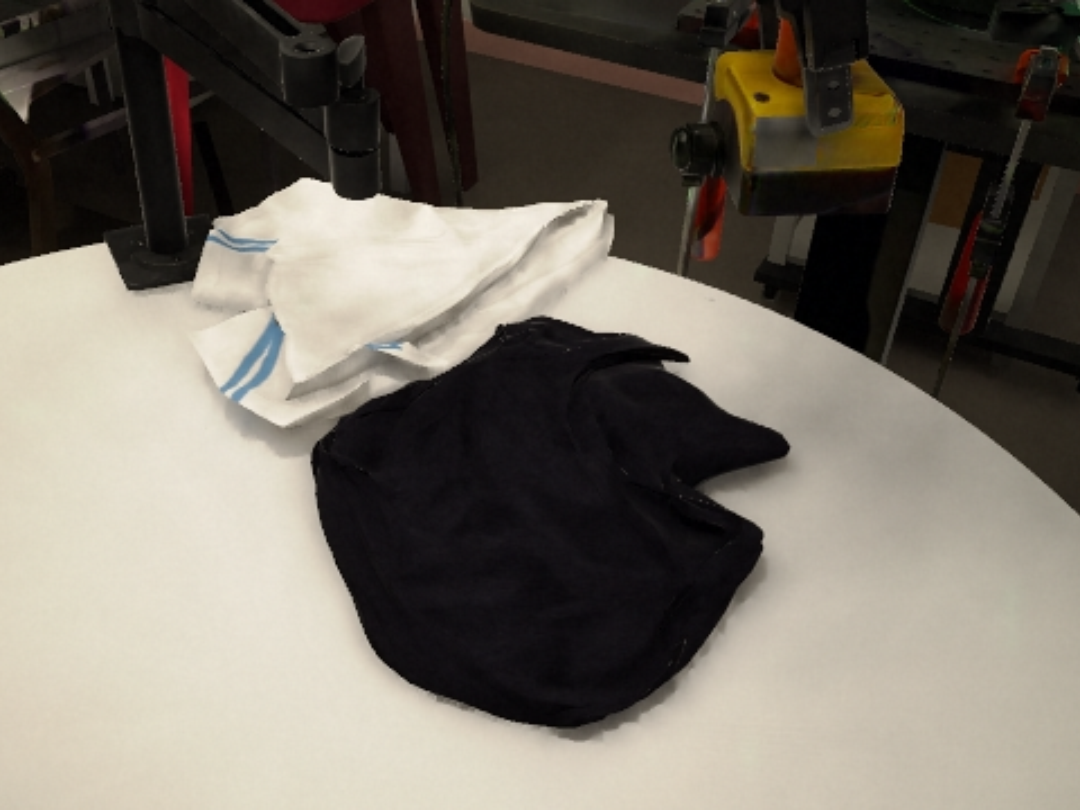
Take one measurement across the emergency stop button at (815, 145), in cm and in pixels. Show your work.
Actual size ≈ 10.8 cm
Edges: (715, 81), (892, 195)
Apparent size = √((892 - 715)² + (195 - 81)²) = 211 px
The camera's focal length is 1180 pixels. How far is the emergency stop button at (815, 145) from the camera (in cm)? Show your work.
Depth = focal length × actual size / apparent size = 1180 × 10.8 / 211 = 60.4 cm
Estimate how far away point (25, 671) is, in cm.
55.5
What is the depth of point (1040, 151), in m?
0.73
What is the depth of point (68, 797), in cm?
50.3
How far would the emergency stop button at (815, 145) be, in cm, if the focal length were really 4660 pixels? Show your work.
Depth = focal length × actual size / apparent size = 4660 × 10.8 / 211 = 238.5 cm
